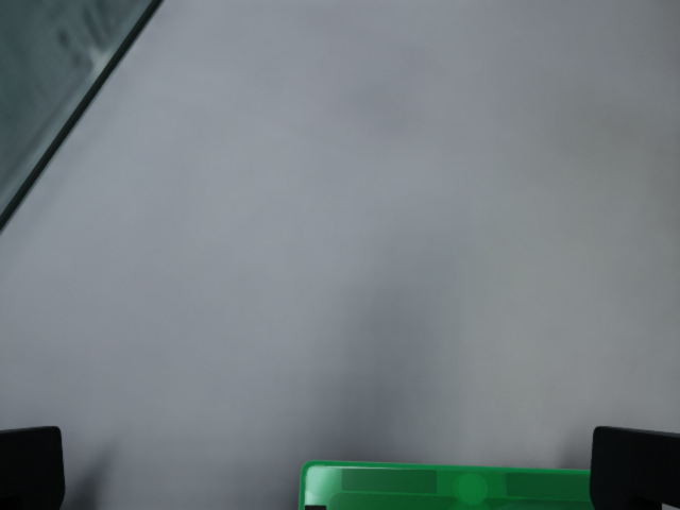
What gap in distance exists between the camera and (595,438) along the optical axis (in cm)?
11.4

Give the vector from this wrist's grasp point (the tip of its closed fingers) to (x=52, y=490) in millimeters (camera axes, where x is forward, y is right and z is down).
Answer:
(-4, -49, 4)

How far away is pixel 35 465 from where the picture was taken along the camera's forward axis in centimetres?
10.5

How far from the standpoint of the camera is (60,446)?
0.375 ft

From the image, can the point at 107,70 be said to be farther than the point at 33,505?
Yes

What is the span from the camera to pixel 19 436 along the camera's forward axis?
100mm

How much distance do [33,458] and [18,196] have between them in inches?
3.27

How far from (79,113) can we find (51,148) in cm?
1.3

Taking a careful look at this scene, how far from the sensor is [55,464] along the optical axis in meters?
0.113

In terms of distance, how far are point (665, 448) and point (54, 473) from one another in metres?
0.102

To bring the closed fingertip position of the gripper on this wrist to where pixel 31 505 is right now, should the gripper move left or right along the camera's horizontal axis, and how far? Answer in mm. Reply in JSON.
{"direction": "left", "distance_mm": 49}

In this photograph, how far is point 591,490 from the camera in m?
0.116

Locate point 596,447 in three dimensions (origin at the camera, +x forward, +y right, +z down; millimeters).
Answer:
(113, 47, 35)

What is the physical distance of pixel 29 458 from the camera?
0.103 m

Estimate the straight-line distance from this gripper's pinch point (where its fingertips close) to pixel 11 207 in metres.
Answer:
0.108

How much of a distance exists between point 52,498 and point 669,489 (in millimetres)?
102

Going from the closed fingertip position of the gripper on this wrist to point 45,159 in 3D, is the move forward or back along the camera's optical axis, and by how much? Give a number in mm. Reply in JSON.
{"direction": "forward", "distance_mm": 50}

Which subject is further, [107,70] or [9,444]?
[107,70]

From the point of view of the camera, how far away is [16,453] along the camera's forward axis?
0.099m

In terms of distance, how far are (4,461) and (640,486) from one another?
0.099m

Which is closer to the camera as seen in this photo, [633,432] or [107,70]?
[633,432]

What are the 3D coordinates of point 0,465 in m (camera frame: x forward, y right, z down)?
(0.095, -0.052, 0.032)

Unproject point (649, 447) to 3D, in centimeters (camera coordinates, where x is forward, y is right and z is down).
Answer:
(9.4, 4.7, 2.9)

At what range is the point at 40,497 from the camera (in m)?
0.107
